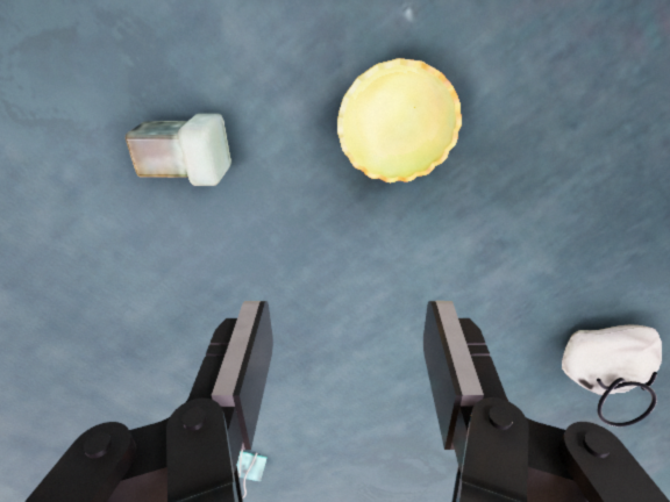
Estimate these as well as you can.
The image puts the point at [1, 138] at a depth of 19 centimetres.
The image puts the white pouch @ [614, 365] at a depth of 22 centimetres.
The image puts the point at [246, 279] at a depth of 23 centimetres.
